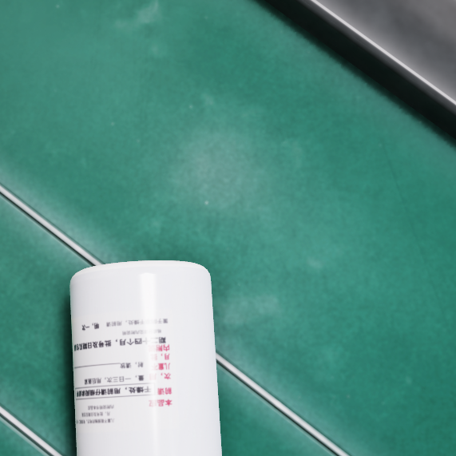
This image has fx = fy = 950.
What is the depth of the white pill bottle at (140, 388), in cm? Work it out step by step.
Physical size ≈ 3.4 cm
Opposite edges: (74, 392), (217, 384)
Apparent size = sqrt((217 - 74)^2 + (392 - 384)^2) = 143 px
Depth = focal length * physical size / apparent size = 950 * 3.4 / 143 = 22.6 cm
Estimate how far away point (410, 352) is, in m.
0.25
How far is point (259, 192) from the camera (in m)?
0.26
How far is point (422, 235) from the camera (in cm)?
25.6
